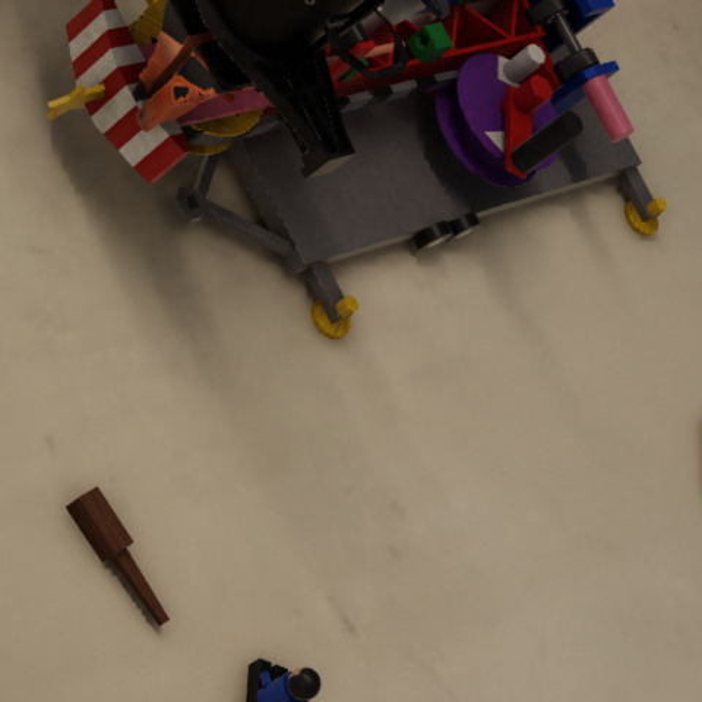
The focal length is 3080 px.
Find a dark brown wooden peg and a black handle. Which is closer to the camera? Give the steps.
Dark brown wooden peg: at (91, 525), depth ≈ 145.6 cm
Black handle: at (515, 108), depth ≈ 169.4 cm
Depths: 145.6 < 169.4
Closer to the camera: dark brown wooden peg
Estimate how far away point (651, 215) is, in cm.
183.4
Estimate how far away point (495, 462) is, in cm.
167.1
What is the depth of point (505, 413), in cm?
169.4
